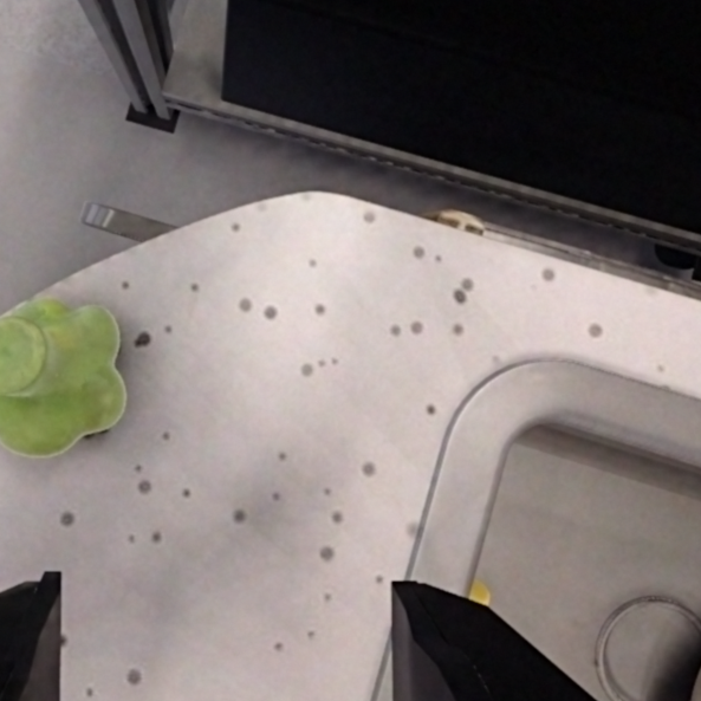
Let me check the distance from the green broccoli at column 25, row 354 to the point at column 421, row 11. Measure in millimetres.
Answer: 265 millimetres.
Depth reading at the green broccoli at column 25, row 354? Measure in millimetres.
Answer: 88 millimetres.
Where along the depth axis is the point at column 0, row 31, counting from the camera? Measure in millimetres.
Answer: 535 millimetres.
